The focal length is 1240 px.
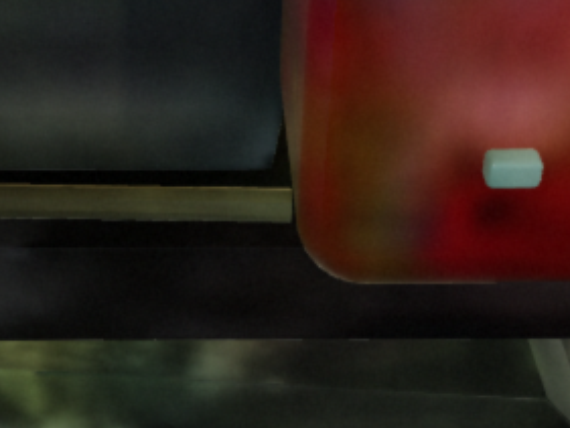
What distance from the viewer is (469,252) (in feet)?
0.806

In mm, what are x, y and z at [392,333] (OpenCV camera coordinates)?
(27, 30, 314)

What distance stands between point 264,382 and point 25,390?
10.2 cm

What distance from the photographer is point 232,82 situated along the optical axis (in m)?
0.305

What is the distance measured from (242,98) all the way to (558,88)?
103mm

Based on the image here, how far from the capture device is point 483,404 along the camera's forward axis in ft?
1.777

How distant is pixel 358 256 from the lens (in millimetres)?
245

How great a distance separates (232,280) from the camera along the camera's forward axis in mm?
301

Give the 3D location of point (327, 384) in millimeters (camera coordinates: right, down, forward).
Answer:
(18, 73, 533)

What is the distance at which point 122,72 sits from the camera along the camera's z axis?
0.302 metres

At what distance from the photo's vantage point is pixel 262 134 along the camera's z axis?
1.033 feet

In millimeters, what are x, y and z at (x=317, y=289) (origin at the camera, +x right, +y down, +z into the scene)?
(8, 18, 304)

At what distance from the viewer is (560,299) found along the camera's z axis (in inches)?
12.23

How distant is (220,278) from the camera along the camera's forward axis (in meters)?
0.301
